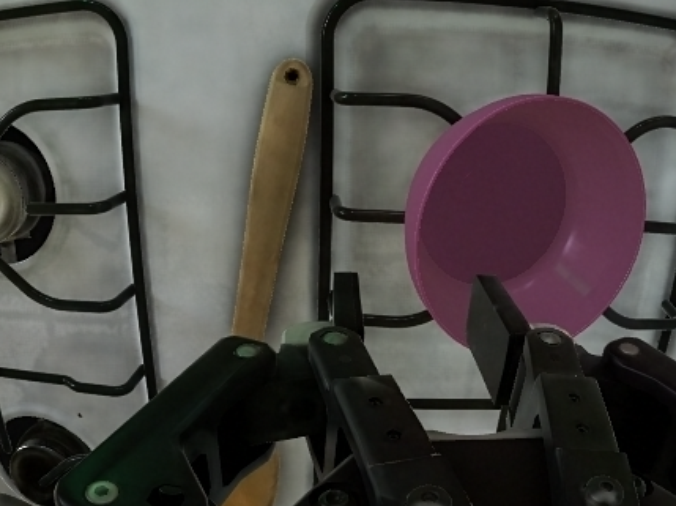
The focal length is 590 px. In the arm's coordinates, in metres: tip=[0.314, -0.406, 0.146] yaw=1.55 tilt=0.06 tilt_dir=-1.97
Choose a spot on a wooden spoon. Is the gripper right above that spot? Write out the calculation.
Wooden spoon: pixel (279, 112)
Going straight down, the gripper lands at: (381, 176)
Error right in the image: about -0.055 m
Error up in the image: about 0.040 m
Image right, in the arm's axes = (cos(yaw), sin(yaw)) = (cos(1.55), sin(1.55)) = (0.021, 1.000)
Image up, in the arm's axes = (-sin(yaw), cos(yaw)) = (-1.000, 0.021)
Move = error right * image right + error up * image up = -0.055 * (0.021, 1.000) + 0.040 * (-1.000, 0.021) = (-0.041, -0.054) m
Goal = tip + move = (0.314, -0.406) + (-0.041, -0.054) = (0.273, -0.460) m
Length of the move = sqrt((-0.041)^2 + (-0.054)^2) = 0.068 m
Lined up (within 0.02 m)? 0.068 >= 0.02, so no
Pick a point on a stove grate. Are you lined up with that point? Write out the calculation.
Stove grate: pixel (326, 49)
Going straight down, the gripper lands at: (381, 176)
Error right in the image: about -0.032 m
Error up in the image: about 0.071 m
Image right, in the arm's axes = (cos(yaw), sin(yaw)) = (cos(1.55), sin(1.55)) = (0.021, 1.000)
Image up, in the arm's axes = (-sin(yaw), cos(yaw)) = (-1.000, 0.021)
Move = error right * image right + error up * image up = -0.032 * (0.021, 1.000) + 0.071 * (-1.000, 0.021) = (-0.072, -0.031) m
Goal = tip + move = (0.314, -0.406) + (-0.072, -0.031) = (0.242, -0.437) m
Length of the move = sqrt((-0.072)^2 + (-0.031)^2) = 0.078 m
Lined up (within 0.02 m)? 0.078 >= 0.02, so no
